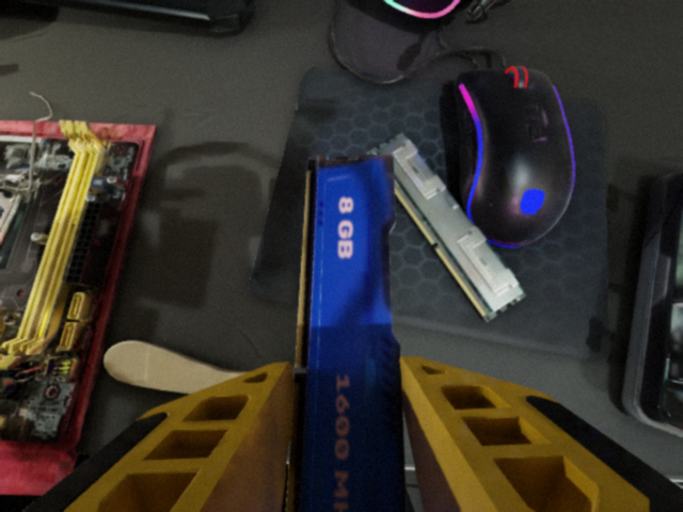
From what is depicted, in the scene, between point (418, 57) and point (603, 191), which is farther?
point (418, 57)

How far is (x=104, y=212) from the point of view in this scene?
0.187m

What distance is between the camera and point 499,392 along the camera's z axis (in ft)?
0.214

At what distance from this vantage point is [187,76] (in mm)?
232

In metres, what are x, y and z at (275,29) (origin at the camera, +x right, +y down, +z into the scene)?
(-0.053, -0.183, 0.242)

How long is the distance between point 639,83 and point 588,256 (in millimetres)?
149

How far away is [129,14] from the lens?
8.84 inches

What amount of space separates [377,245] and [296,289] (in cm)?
9.7

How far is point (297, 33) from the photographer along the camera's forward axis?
0.240m

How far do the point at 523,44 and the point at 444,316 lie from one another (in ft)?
0.734

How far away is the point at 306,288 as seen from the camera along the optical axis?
4.01 inches

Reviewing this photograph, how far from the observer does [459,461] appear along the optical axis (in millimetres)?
48

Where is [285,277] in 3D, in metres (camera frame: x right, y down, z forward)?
(-0.035, 0.014, 0.189)

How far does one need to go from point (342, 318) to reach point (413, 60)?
226mm

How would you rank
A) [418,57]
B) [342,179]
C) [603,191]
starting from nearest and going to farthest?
[342,179] < [603,191] < [418,57]

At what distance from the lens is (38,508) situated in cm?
4.1

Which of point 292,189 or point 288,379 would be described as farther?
point 292,189
